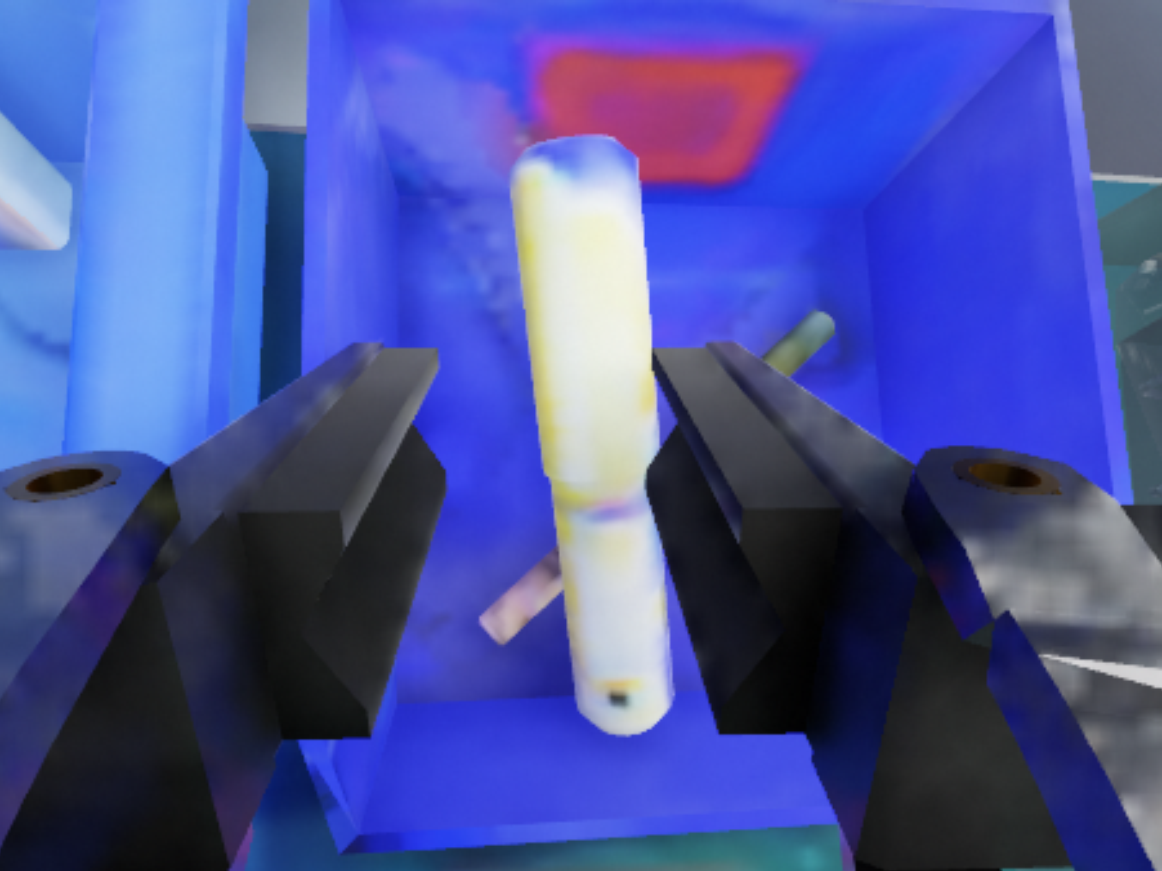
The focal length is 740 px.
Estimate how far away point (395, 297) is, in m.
0.158
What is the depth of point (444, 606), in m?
0.154
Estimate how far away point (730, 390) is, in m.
0.084
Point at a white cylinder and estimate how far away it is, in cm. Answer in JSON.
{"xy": [614, 601], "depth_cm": 13.0}
